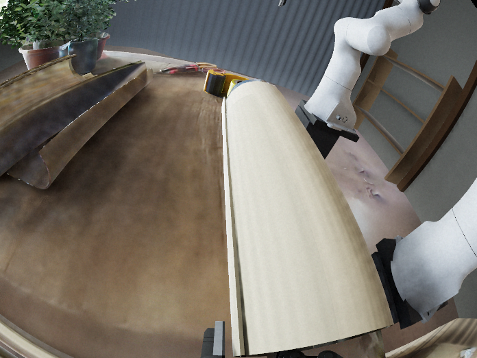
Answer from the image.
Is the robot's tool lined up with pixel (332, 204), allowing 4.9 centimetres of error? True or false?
False.
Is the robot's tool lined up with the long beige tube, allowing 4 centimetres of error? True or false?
False.
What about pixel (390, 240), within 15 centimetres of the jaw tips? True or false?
False.
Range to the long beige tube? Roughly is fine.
13 centimetres.
